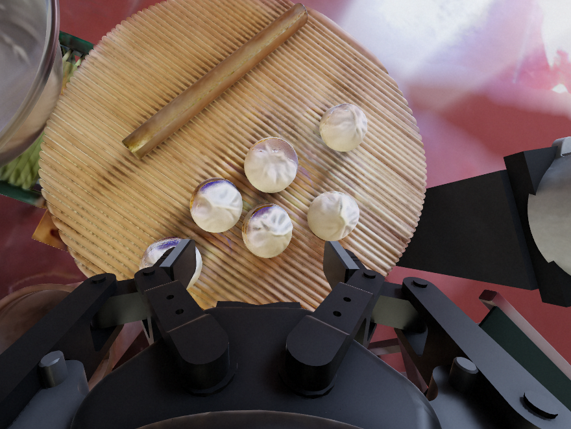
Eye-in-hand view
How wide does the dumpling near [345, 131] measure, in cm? I'd put it at 5.8 cm.
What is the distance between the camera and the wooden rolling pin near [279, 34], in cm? Depth: 31.6 cm.
